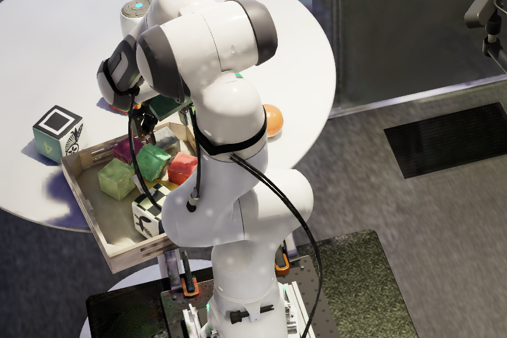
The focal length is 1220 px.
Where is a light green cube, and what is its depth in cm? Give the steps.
Location: (118, 181)
Edges: (104, 166), (128, 192)
Span in pixels = sqrt((128 - 104)^2 + (192 - 166)^2) = 35 px
True span ≈ 7.4 cm
Distance from the camera = focal length * true span / span in pixels = 1220 * 7.4 / 35 = 257.9 cm
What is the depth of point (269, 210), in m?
2.01
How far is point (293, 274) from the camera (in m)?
2.42
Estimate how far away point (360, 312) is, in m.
2.37
